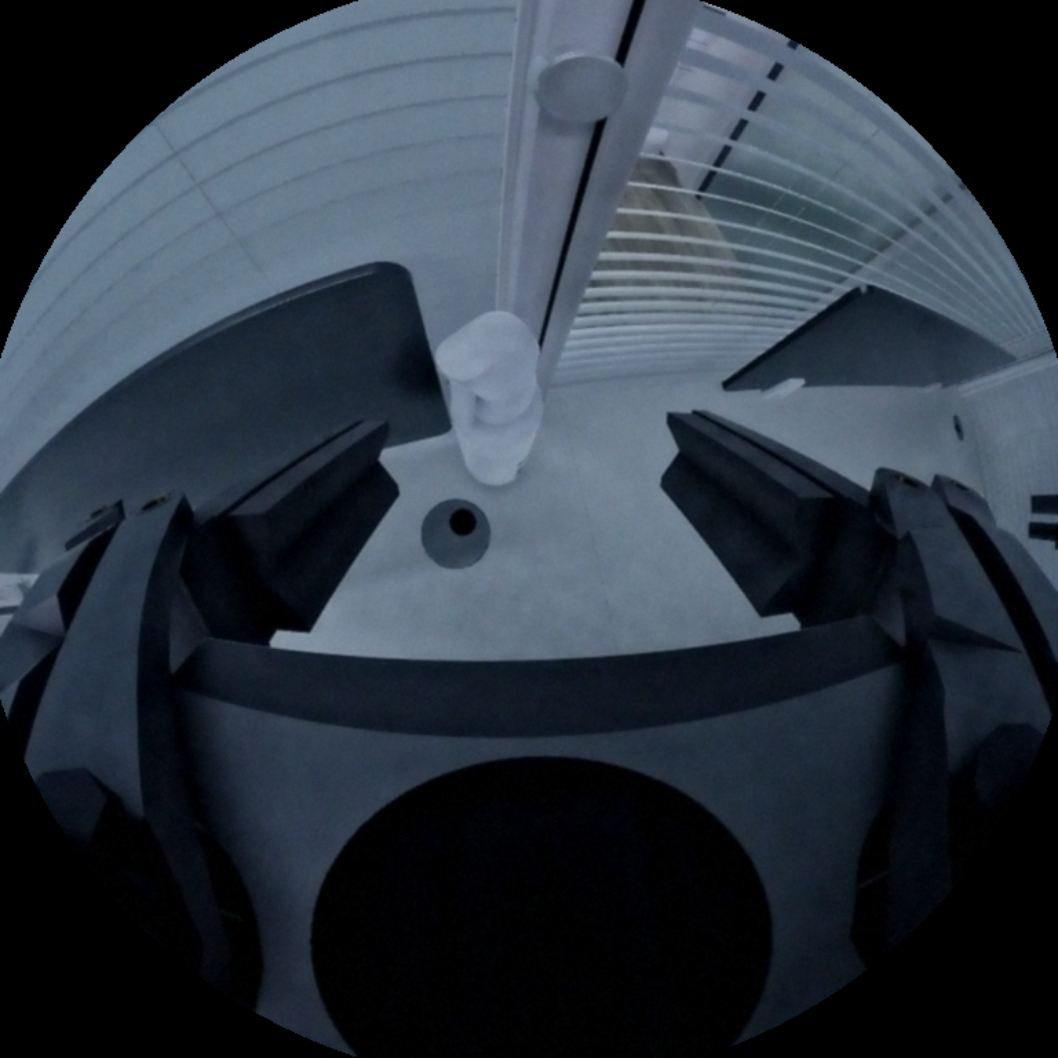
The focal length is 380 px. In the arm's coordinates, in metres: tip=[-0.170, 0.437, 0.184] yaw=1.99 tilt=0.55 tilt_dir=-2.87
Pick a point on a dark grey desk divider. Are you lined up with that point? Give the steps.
Dark grey desk divider: pixel (863, 327)
Going straight down, the gripper lands at: (503, 521)
Offset right in the image ≈ 0.324 m
Offset up in the image ≈ 0.159 m
Image right, in the arm's axes = (cos(yaw), sin(yaw)) = (cos(1.99), sin(1.99)) = (-0.407, 0.913)
Image up, in the arm's axes = (-sin(yaw), cos(yaw)) = (-0.913, -0.407)
Move = offset right × image right + offset up × image up = 0.324 × (-0.407, 0.913) + 0.159 × (-0.913, -0.407) = (-0.277, 0.231) m
Goal = tip + move = (-0.170, 0.437) + (-0.277, 0.231) = (-0.447, 0.668) m
Length of the move = √((-0.277)² + 0.231²) = 0.361 m
Lined up (within 0.02 m)? 0.361 ≥ 0.02, so no
